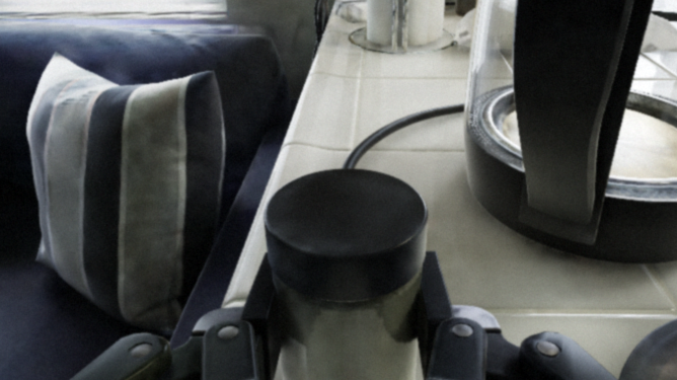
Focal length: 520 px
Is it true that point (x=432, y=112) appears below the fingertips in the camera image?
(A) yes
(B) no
B
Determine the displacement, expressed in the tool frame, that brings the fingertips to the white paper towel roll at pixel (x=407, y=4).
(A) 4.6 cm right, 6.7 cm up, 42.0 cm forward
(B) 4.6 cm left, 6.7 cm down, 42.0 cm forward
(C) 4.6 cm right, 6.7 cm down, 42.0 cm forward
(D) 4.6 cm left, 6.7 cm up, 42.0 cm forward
A
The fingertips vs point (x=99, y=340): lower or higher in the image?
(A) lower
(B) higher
B
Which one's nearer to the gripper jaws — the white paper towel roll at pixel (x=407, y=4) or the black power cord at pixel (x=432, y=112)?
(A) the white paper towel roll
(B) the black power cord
B
